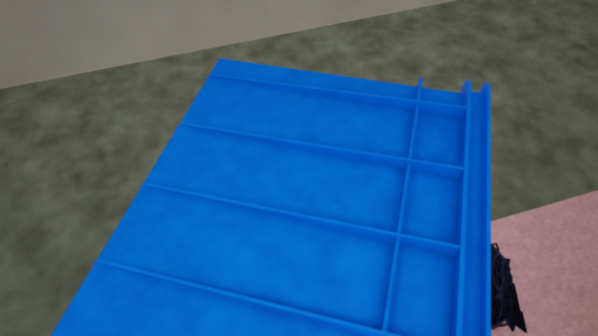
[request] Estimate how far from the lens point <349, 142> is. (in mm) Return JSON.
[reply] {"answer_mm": 438}
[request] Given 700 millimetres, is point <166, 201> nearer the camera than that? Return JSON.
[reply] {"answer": true}
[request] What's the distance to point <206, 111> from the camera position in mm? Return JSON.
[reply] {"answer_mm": 473}
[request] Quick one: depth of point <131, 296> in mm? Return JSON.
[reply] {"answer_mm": 344}
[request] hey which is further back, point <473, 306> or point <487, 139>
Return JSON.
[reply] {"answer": "point <487, 139>"}
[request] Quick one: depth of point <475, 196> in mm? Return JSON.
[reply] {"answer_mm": 387}
